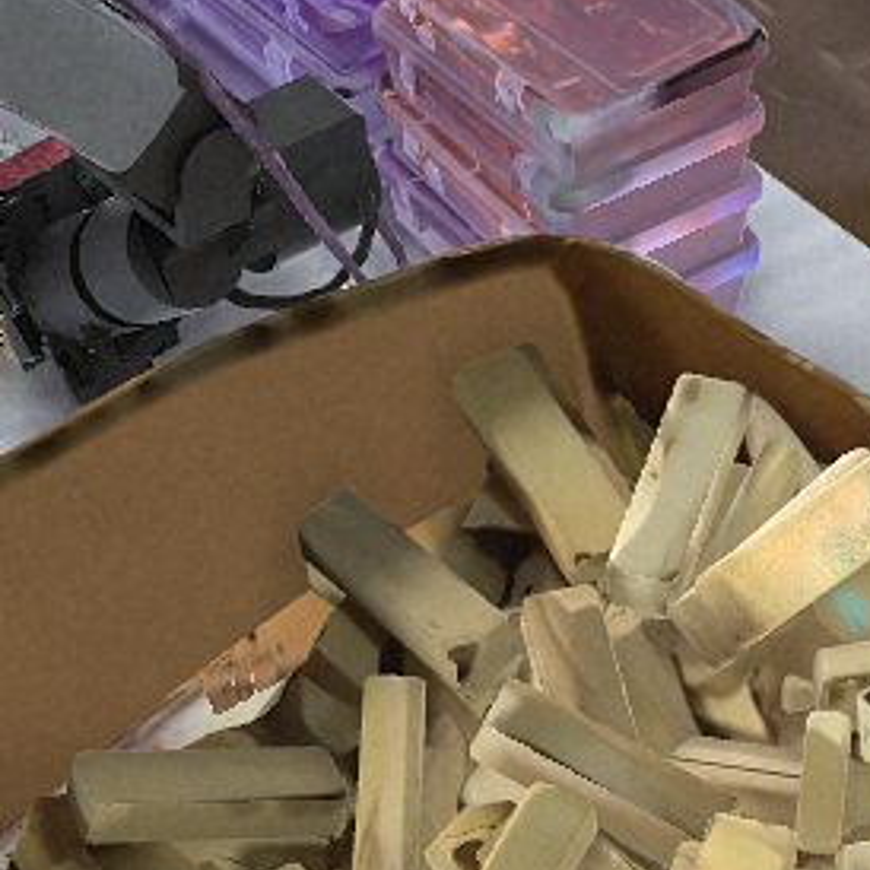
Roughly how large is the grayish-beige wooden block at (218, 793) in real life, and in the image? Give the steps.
Real span: about 11.1 cm
Edges: (69, 797), (346, 790)
Span in pixels = sqrt((346 - 69)^2 + (797 - 790)^2) = 277 px
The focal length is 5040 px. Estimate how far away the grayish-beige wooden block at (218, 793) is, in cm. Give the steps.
Distance = focal length * real span / span in pixels = 5040 * 11.1 / 277 = 202.0 cm
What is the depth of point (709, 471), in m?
2.044
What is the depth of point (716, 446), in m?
2.053
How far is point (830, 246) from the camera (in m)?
2.407
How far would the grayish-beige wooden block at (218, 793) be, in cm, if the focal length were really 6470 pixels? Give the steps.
Distance = focal length * real span / span in pixels = 6470 * 11.1 / 277 = 259.3 cm
